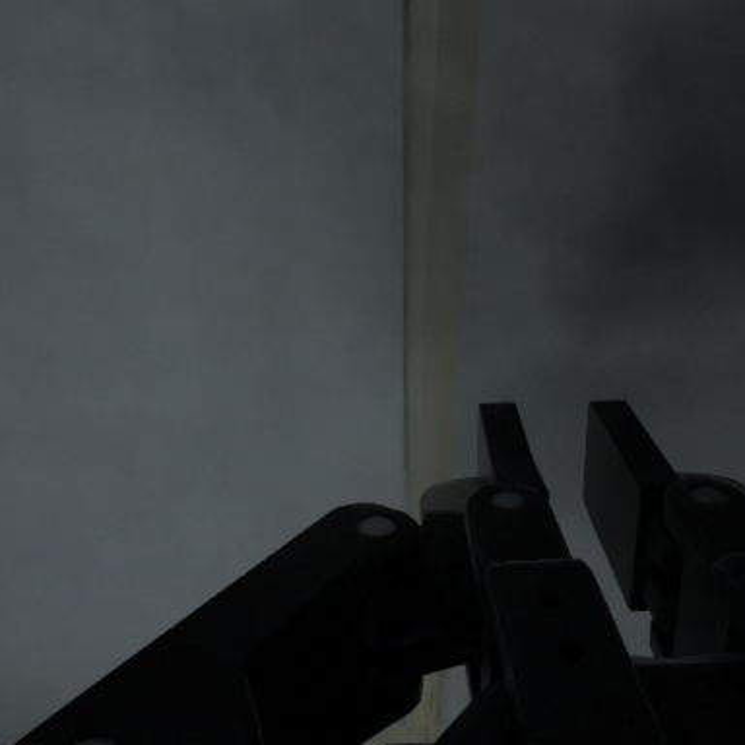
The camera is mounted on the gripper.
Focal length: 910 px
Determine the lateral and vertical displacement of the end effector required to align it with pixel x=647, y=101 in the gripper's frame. Move the gripper 25mm to the right and 60mm up.
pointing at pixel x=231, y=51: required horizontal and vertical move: Jog 60mm to the left and 70mm up.
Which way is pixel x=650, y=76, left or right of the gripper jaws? Easy: right.
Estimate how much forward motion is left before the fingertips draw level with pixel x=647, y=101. 41mm or so.
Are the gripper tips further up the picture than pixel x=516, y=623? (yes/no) Yes.
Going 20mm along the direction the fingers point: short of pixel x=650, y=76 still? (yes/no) yes
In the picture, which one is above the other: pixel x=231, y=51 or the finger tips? In the picture, pixel x=231, y=51 is above the finger tips.
